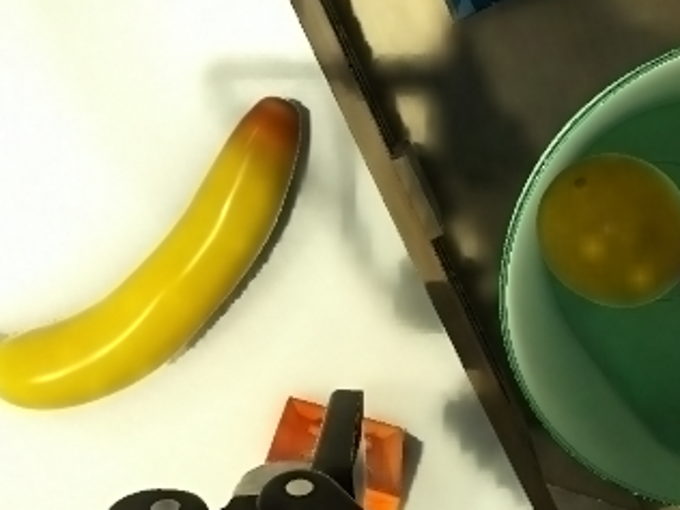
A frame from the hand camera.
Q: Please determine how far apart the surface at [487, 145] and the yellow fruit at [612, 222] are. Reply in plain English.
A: Close to 70 millimetres.
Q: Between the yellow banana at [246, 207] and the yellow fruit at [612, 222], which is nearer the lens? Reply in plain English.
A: The yellow fruit is closer.
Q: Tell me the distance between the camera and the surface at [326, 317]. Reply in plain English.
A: That's 322 millimetres.
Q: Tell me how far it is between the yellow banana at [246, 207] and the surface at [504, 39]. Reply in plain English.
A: Somewhere around 118 millimetres.
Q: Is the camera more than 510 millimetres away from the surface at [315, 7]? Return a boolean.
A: false
